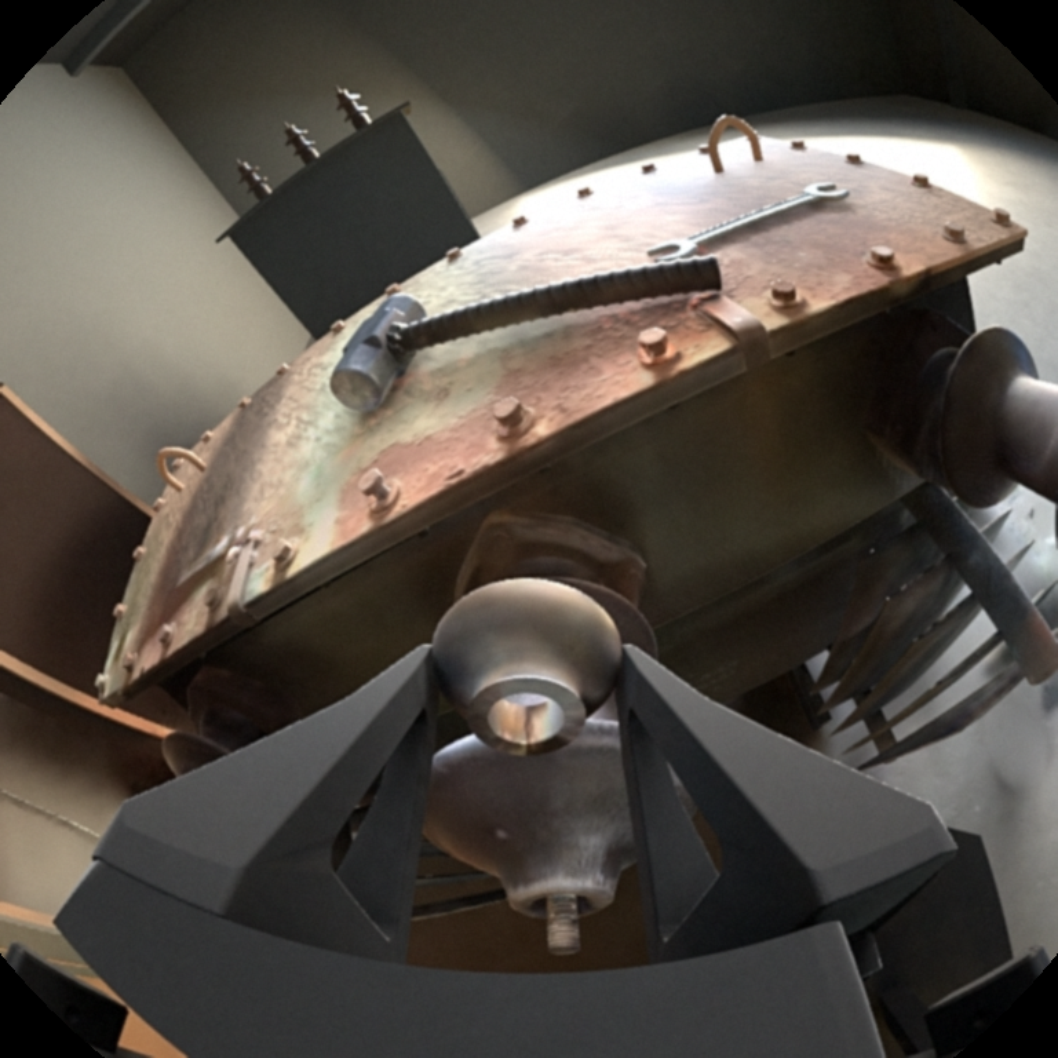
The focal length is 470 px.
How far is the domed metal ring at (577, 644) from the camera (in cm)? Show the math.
Physical size ≈ 3.5 cm
Edge pixels: (464, 597), (586, 720)
Apparent size = √((586 - 464)² + (720 - 597)²) = 173 px
Depth = focal length · physical size / apparent size = 470 · 3.5 / 173 = 9.5 cm
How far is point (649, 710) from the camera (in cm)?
7.6
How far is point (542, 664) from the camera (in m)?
0.086
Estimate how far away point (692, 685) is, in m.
0.765
